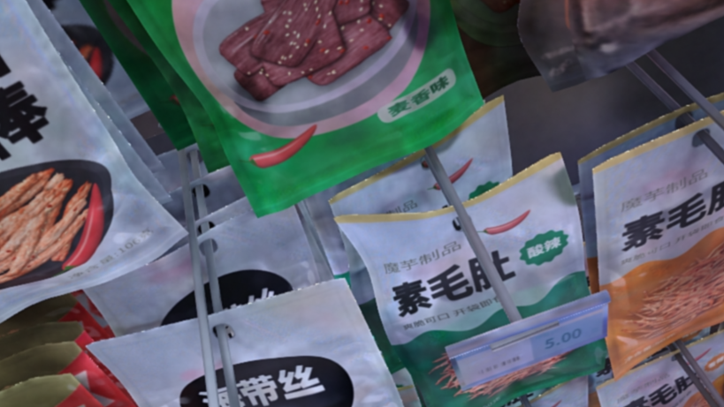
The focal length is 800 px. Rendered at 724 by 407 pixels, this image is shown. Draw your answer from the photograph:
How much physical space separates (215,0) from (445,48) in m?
0.126

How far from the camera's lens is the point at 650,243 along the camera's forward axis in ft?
1.827

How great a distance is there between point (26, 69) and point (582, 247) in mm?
368

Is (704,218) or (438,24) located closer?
(438,24)

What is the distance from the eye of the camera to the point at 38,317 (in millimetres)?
582

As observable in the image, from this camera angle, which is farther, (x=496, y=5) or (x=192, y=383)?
(x=192, y=383)

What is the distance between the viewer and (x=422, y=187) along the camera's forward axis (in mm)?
570

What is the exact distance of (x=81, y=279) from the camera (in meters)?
0.462

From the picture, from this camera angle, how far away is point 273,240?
578mm

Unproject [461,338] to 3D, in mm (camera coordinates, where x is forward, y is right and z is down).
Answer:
(580, 73, 99)

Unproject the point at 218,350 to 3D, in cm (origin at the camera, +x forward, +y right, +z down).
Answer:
(50.5, -9.1, 9.3)

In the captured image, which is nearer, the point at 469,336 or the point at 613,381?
the point at 469,336

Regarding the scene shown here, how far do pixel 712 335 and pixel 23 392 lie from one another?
0.576 meters

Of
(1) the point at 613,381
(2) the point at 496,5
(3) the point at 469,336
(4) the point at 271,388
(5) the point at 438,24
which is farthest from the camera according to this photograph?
(1) the point at 613,381

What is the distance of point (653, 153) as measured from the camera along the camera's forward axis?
0.495 m

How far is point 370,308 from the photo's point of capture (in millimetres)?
625

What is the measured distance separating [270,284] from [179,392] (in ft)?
0.353

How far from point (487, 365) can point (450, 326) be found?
156 mm

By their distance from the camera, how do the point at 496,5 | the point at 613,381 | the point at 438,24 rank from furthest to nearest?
the point at 613,381 → the point at 496,5 → the point at 438,24

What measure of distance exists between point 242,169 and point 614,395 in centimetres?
46.5

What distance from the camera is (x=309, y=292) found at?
1.574 feet

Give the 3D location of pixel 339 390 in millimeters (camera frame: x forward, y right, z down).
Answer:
(554, -16, 131)

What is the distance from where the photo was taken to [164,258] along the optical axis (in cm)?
54.2
